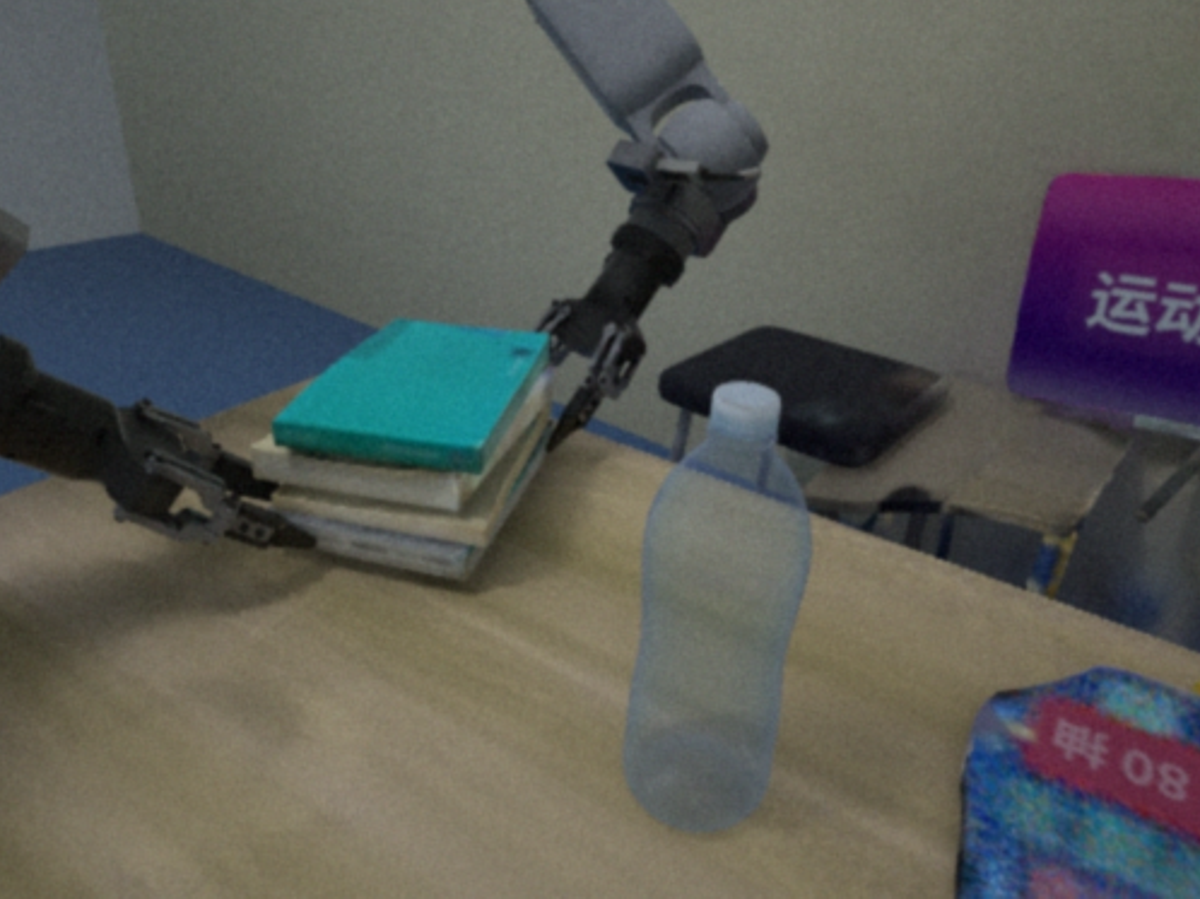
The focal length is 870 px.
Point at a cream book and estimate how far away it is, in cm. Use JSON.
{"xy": [319, 504], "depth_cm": 54.9}
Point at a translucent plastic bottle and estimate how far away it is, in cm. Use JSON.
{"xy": [740, 516], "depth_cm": 33.8}
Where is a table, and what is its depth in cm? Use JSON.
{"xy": [1044, 476], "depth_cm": 134.7}
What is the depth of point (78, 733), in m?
0.433
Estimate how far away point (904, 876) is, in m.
0.398
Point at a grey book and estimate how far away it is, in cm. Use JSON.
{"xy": [418, 555], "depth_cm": 54.4}
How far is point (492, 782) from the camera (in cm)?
42.7
